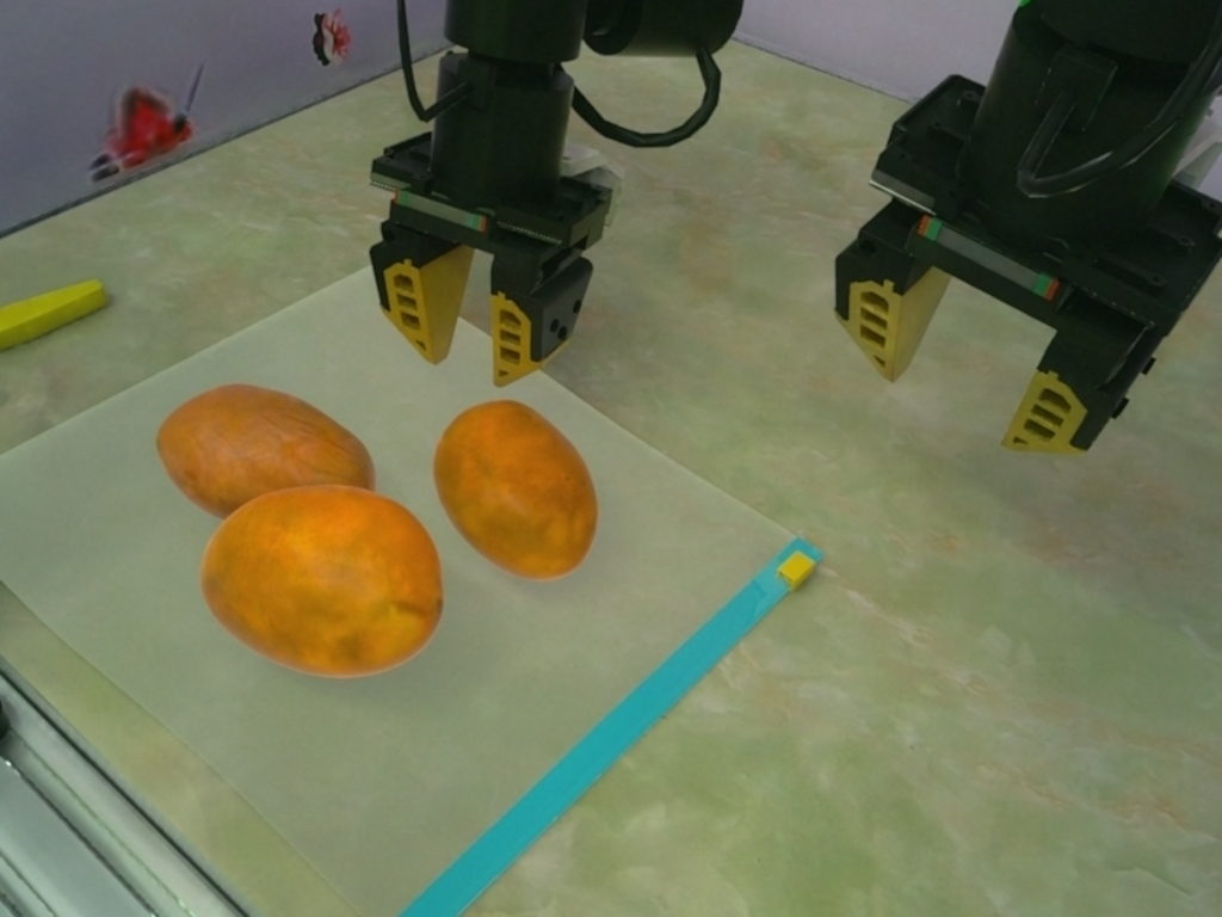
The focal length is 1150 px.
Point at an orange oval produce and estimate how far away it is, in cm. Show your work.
Location: (513, 478)
Opposite edges: (449, 423), (585, 558)
Size in pixels = √((585 - 449)² + (558 - 423)²) = 192 px
Actual size ≈ 8.3 cm
Depth = focal length · actual size / size in pixels = 1150 · 8.3 / 192 = 49.7 cm
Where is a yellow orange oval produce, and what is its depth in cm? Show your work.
Location: (294, 591)
Opposite edges: (200, 581), (442, 581)
Size in pixels = 442 - 200 = 242 px
Actual size ≈ 9.3 cm
Depth = focal length · actual size / size in pixels = 1150 · 9.3 / 242 = 44.2 cm
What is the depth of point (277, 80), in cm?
91.1
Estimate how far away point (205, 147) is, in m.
0.862
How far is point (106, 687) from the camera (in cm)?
45.5
